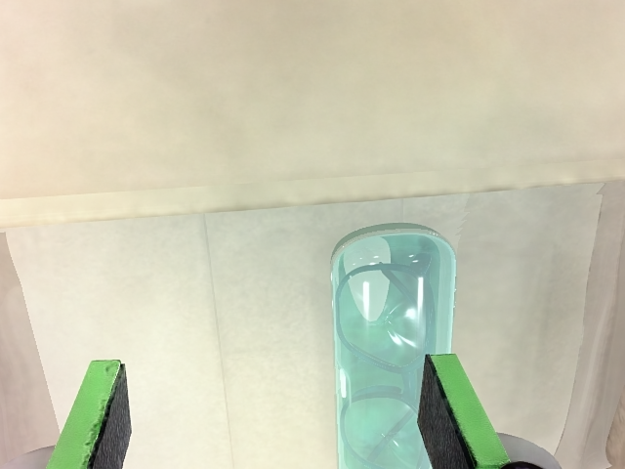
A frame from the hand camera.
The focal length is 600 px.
[request] Give me the range from the camera to the spot at (437, 398).
[reply] 13.9 cm
[request] The spot at (184, 184) or the spot at (442, 404), which one's closer?
[reply] The spot at (442, 404)
[request] In terms of distance to the camera, which is greater: the spot at (493, 155) or the spot at (82, 434)?
[reply] The spot at (493, 155)
[request] does the camera sit more than 29 cm from the spot at (64, 161)
[reply] Nope
[request] Taking 33 cm as the threshold, is the spot at (340, 147) beyond it from the camera?
[reply] Nope
